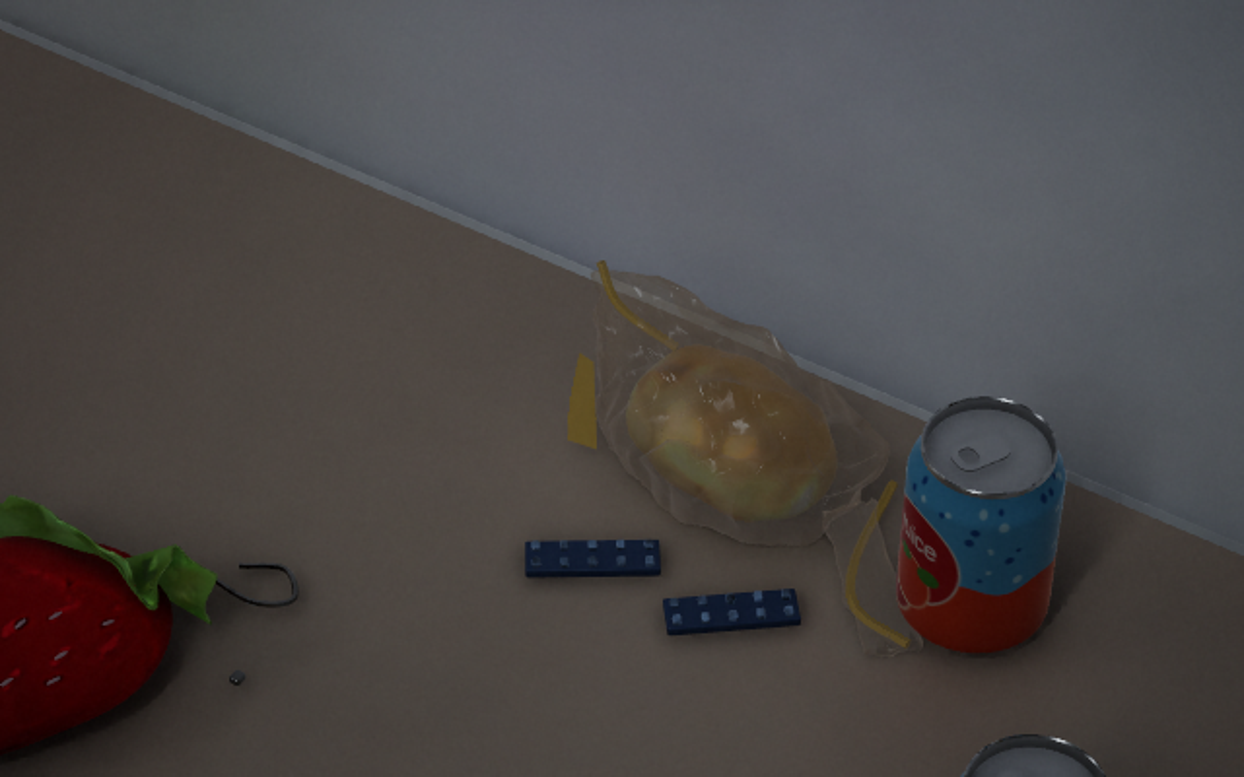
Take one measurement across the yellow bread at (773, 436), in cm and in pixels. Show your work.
Real size ≈ 7.5 cm
Edges: (709, 526), (817, 375)
Size in the image = √((817 - 709)² + (526 - 375)²) = 186 px
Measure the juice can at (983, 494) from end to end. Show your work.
Real size ≈ 10.2 cm
Edges: (969, 652), (993, 396)
Size in the image = √((993 - 969)² + (652 - 396)²) = 257 px
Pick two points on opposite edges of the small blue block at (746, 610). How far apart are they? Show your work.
Real size ≈ 5.4 cm
Edges: (664, 617), (798, 606)
Size in the image = √((798 - 664)² + (617 - 606)²) = 134 px
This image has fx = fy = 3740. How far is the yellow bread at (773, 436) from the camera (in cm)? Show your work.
Depth = focal length · real size / size in the image = 3740 · 7.5 / 186 = 150.8 cm
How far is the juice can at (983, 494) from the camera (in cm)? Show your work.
Depth = focal length · real size / size in the image = 3740 · 10.2 / 257 = 148.4 cm
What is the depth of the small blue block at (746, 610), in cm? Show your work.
Depth = focal length · real size / size in the image = 3740 · 5.4 / 134 = 150.7 cm
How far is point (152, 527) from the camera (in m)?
1.52
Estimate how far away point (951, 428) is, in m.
1.44
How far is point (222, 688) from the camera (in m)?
1.46
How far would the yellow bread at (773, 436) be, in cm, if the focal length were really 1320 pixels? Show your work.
Depth = focal length · real size / size in the image = 1320 · 7.5 / 186 = 53.2 cm
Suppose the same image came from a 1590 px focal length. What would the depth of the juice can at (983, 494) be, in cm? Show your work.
Depth = focal length · real size / size in the image = 1590 · 10.2 / 257 = 63.1 cm
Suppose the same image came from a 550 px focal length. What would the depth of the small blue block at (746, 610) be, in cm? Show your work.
Depth = focal length · real size / size in the image = 550 · 5.4 / 134 = 22.2 cm
